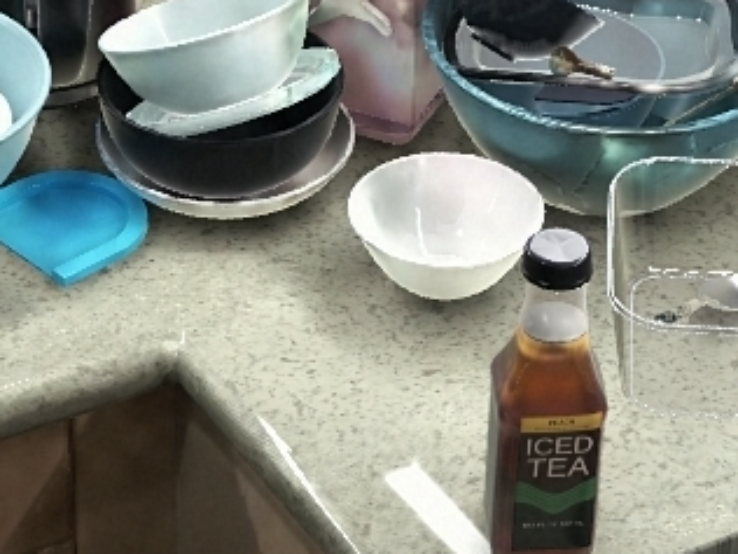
<question>How far is it from the shallow blue container at column 89, row 218 over to point column 475, row 449 (metres)?</question>
<answer>The real-world distance between the shallow blue container at column 89, row 218 and point column 475, row 449 is approximately 0.35 meters.</answer>
<question>i need the depth for point column 246, row 246
(Unit: metres)</question>
<answer>The camera sees point column 246, row 246 at a depth of 2.43 meters.</answer>
<question>Is the shallow blue container at column 89, row 218 less than 6 meters from the camera?</question>
<answer>Yes.</answer>
<question>Distance of point column 276, row 466 from the lens (metres)?</question>
<answer>The depth of point column 276, row 466 is 2.25 meters.</answer>
<question>what depth is point column 475, row 449 at
(Unit: metres)</question>
<answer>Point column 475, row 449 is at a depth of 2.26 meters.</answer>
<question>Tell me the distance from the viewpoint to point column 526, row 73. (Unit: metres)</question>
<answer>The camera depth at point column 526, row 73 is 2.43 meters.</answer>
<question>How far back from the lens is point column 80, row 536 (metres)?</question>
<answer>Relative to the camera, point column 80, row 536 sits at a depth of 2.43 meters.</answer>
